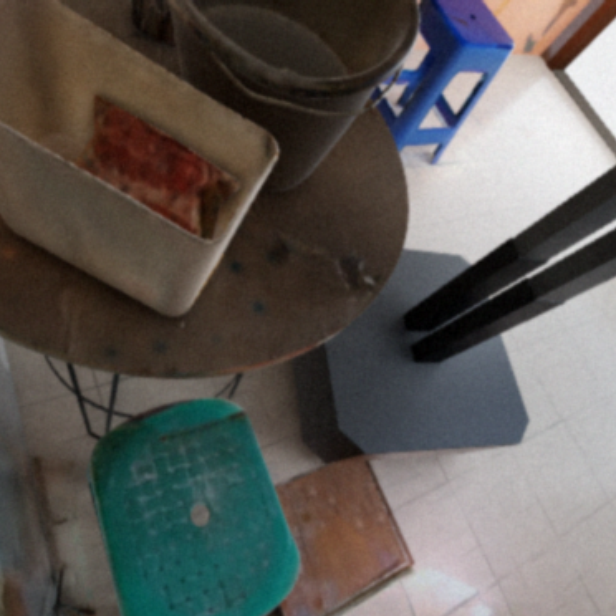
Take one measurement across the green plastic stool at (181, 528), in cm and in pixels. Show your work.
Physical span ≈ 24.9 cm
Edges: (107, 556), (276, 494)
Span in pixels = √((276 - 107)² + (556 - 494)²) = 180 px
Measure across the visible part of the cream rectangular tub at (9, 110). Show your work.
Physical span ≈ 16.2 cm
Edges: (15, 231), (128, 47)
Span in pixels = √((128 - 15)² + (231 - 47)²) = 216 px
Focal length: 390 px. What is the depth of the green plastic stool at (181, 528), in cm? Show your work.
Distance from the camera = focal length × physical span / span in pixels = 390 × 24.9 / 180 = 54.0 cm
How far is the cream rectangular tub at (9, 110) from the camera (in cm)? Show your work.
Distance from the camera = focal length × physical span / span in pixels = 390 × 16.2 / 216 = 29.2 cm
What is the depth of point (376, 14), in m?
0.383
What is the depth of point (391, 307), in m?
1.099
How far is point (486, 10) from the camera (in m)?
1.412
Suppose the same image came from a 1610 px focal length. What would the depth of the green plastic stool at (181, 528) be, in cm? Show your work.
Distance from the camera = focal length × physical span / span in pixels = 1610 × 24.9 / 180 = 222.7 cm
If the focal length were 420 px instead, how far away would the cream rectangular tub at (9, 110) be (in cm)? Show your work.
Distance from the camera = focal length × physical span / span in pixels = 420 × 16.2 / 216 = 31.5 cm
